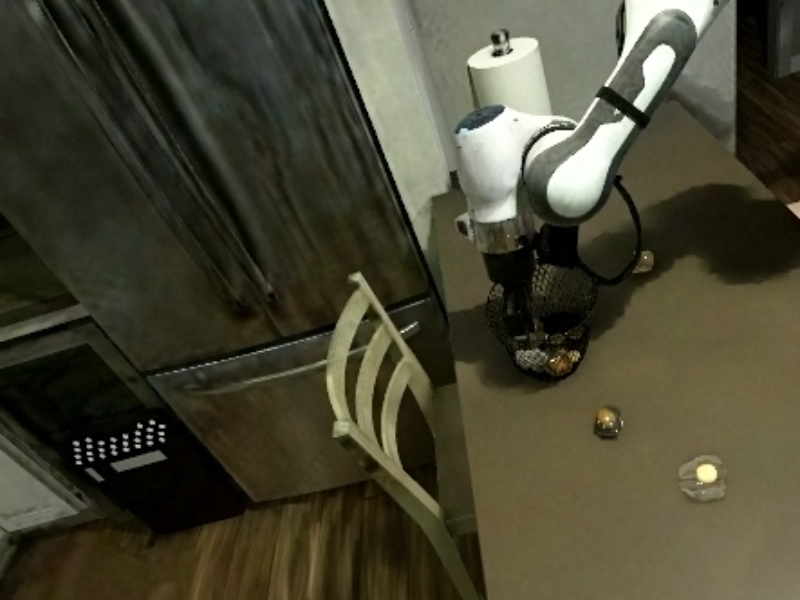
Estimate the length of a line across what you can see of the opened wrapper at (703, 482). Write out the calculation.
Actual size ≈ 5.5 cm
Edges: (703, 455), (703, 500)
Apparent size = 500 − 455 = 45 px
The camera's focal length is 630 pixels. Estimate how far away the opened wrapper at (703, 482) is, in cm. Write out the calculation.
Depth = focal length × actual size / apparent size = 630 × 5.5 / 45 = 77.0 cm
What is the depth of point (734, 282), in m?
1.023
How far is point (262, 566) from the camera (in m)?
2.011
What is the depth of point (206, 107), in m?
1.274
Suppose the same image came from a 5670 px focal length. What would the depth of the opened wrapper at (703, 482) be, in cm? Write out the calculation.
Depth = focal length × actual size / apparent size = 5670 × 5.5 / 45 = 693.0 cm
